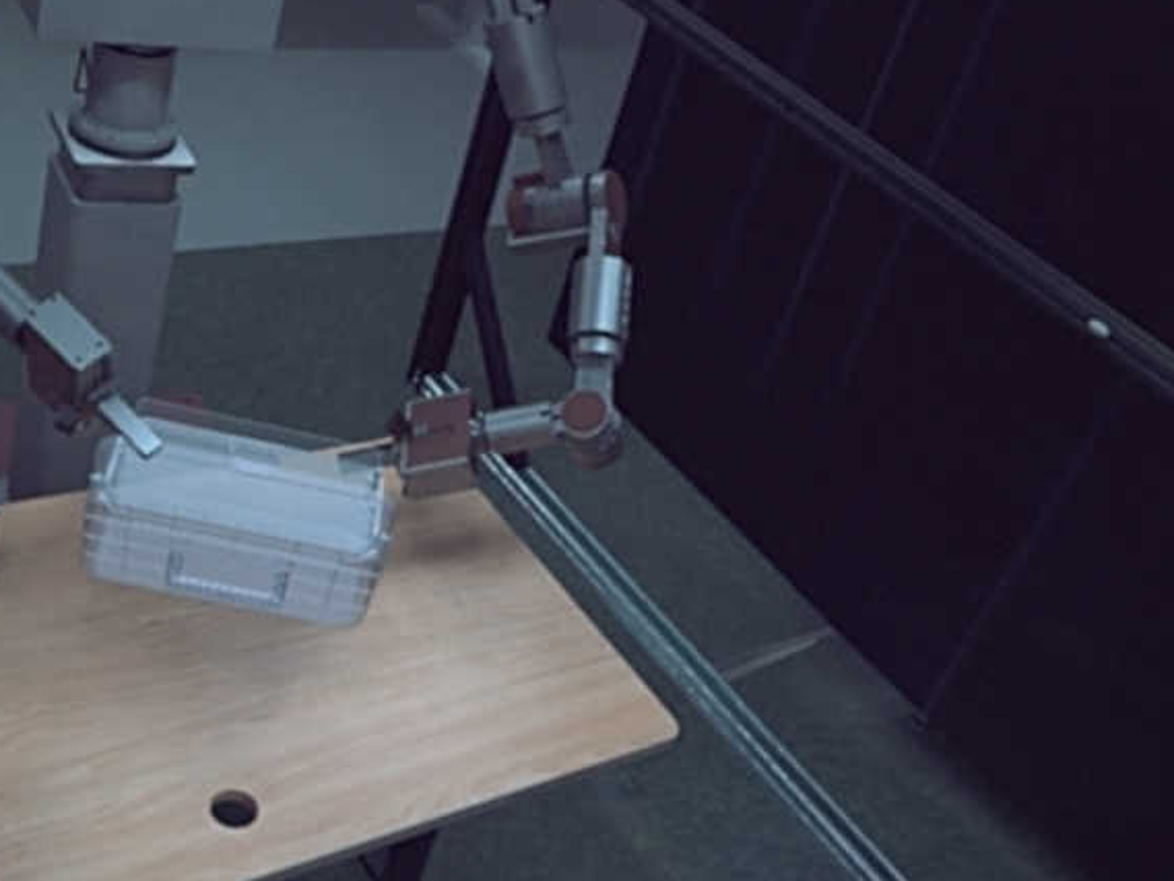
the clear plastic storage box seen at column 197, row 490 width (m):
0.31
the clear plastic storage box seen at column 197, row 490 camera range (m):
1.67
